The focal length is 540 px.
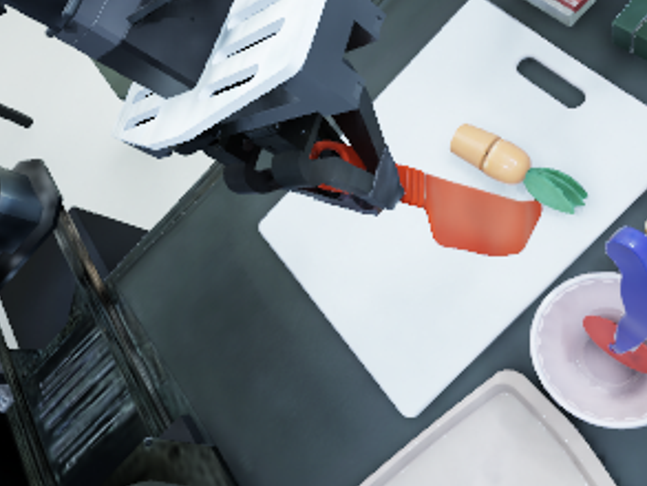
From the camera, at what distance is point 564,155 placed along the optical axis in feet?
1.598

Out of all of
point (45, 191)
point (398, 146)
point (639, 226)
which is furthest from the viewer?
point (45, 191)

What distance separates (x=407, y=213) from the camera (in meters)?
0.551

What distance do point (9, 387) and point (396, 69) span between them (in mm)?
641

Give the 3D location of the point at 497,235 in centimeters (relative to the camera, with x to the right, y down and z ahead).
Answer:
(11.1, -0.7, 32.7)

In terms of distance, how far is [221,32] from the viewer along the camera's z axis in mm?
196

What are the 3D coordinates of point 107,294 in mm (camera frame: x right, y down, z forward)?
(-274, 60, 732)

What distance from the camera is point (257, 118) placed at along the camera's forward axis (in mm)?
188

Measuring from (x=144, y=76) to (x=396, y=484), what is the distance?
1.430ft

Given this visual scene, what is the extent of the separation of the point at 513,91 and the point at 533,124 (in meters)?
0.043

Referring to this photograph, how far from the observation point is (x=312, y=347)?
0.578 meters

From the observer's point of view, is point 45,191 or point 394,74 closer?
point 394,74

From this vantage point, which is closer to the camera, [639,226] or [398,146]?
[639,226]

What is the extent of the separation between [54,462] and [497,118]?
66.4 centimetres

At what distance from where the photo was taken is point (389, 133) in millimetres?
582

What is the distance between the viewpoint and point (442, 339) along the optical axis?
50.7cm

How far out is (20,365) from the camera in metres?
0.779
